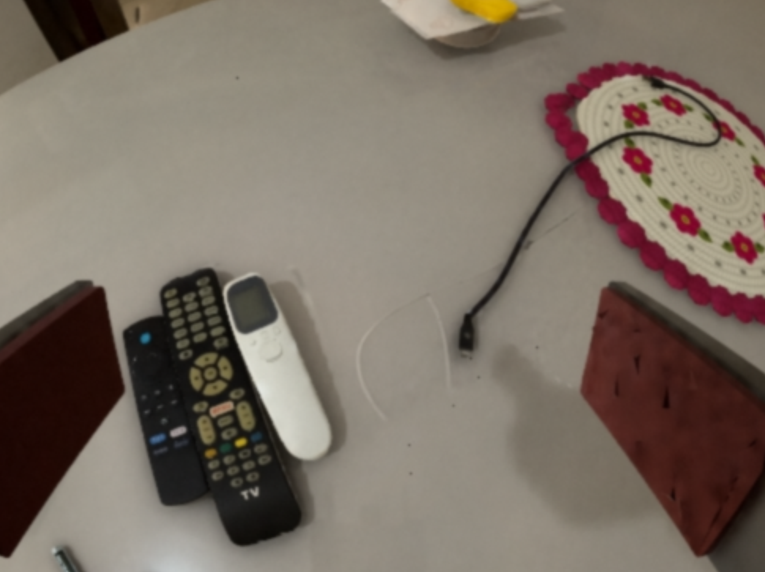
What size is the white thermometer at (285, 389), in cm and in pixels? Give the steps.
Physical size ≈ 13.7 cm
Edge pixels: (238, 277), (315, 458)
Size in pixels = √((315 − 238)² + (458 − 277)²) = 197 px
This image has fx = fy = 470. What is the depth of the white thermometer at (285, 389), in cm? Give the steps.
Depth = focal length × physical size ÷ size in pixels = 470 × 13.7 ÷ 197 = 32.7 cm
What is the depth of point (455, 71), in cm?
47.7
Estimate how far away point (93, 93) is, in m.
0.493
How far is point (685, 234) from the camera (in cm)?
37.4
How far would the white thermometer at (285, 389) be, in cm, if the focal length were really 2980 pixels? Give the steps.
Depth = focal length × physical size ÷ size in pixels = 2980 × 13.7 ÷ 197 = 207.2 cm
